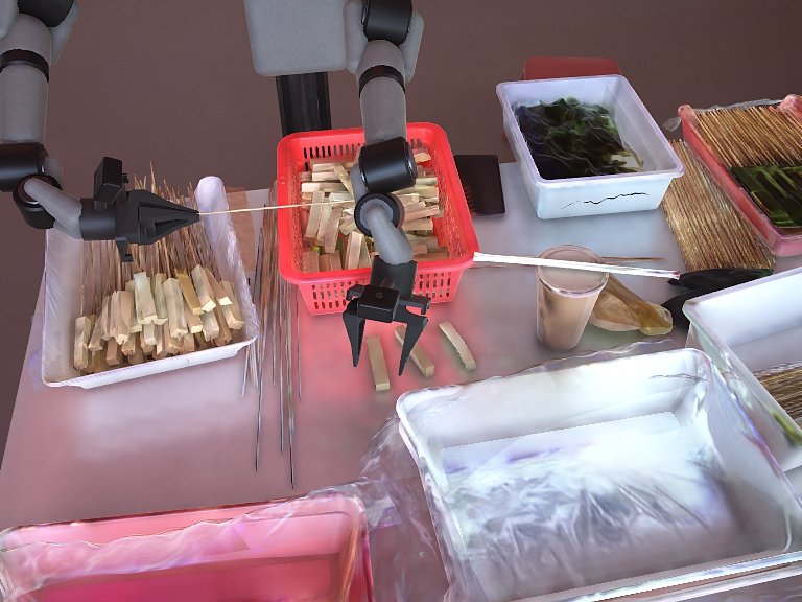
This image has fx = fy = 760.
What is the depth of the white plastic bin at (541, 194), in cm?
124.9
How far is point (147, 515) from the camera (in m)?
0.787
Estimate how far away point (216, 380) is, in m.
1.017
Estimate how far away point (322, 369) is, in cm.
103.0
